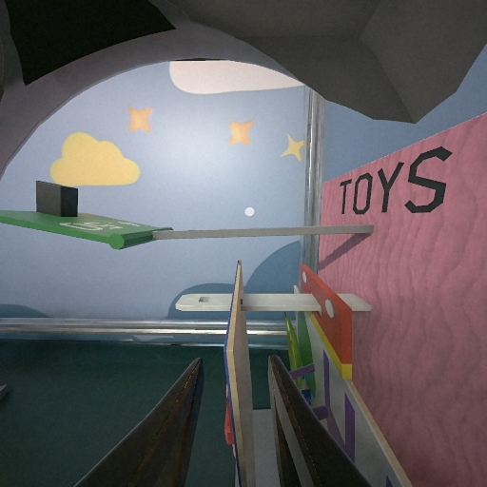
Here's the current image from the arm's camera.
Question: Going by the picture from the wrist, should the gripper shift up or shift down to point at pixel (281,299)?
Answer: Up

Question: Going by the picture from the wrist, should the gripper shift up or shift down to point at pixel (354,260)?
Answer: Up

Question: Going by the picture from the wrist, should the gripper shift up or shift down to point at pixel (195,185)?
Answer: Up

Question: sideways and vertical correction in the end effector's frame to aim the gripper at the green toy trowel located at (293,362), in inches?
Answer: Right 3.0 inches; down 4.9 inches

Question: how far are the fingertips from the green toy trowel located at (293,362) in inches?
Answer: 7.3 inches

